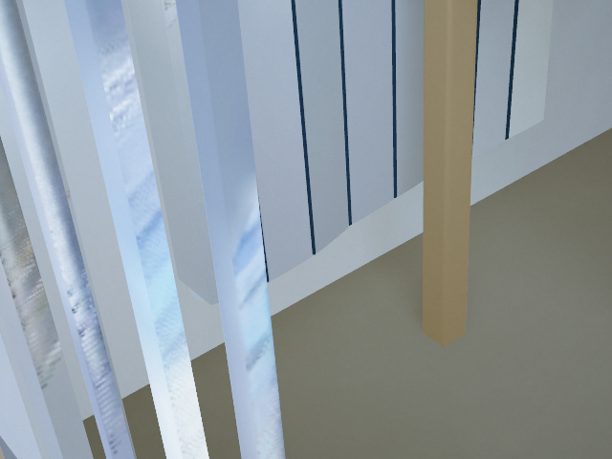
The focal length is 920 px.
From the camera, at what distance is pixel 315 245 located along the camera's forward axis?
1121mm

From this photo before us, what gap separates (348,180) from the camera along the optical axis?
1139 millimetres

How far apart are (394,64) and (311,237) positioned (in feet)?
0.76

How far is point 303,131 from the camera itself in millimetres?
1033

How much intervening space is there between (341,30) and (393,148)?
0.21m

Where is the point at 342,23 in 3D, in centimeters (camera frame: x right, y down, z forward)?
(4.1, -23.0, 102.6)

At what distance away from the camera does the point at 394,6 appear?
1.07 meters

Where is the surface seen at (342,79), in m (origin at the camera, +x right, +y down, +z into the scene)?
(0.042, -0.173, 1.062)

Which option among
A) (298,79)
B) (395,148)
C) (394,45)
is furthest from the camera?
(395,148)

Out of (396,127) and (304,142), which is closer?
(304,142)

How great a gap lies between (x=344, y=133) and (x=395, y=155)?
11.1cm

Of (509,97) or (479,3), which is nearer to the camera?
(479,3)

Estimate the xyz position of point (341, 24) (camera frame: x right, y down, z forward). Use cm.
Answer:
(4.0, -22.9, 102.5)

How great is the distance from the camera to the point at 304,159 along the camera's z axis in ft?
3.46

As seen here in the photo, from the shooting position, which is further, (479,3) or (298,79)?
(479,3)

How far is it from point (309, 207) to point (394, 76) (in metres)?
0.19

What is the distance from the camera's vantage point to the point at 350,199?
3.791 ft

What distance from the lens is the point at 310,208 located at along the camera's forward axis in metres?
1.09

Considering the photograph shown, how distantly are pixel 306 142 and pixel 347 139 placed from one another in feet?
0.27

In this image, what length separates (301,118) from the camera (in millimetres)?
1024

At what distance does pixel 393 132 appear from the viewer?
1.17 meters

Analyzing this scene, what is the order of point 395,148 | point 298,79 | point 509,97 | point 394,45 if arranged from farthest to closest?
point 509,97 → point 395,148 → point 394,45 → point 298,79

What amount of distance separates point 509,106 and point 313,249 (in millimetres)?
390
